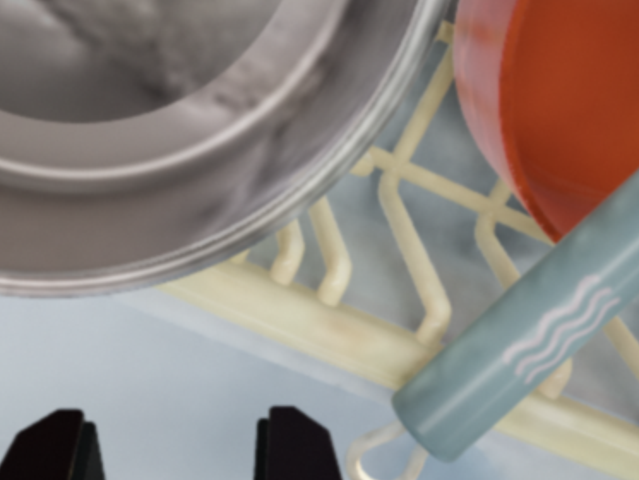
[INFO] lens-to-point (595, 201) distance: 22.5cm
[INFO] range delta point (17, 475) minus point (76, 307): -11.8cm
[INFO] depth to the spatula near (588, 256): 15.5cm
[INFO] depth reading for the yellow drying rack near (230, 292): 16.1cm
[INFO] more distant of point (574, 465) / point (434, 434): Point (574, 465)
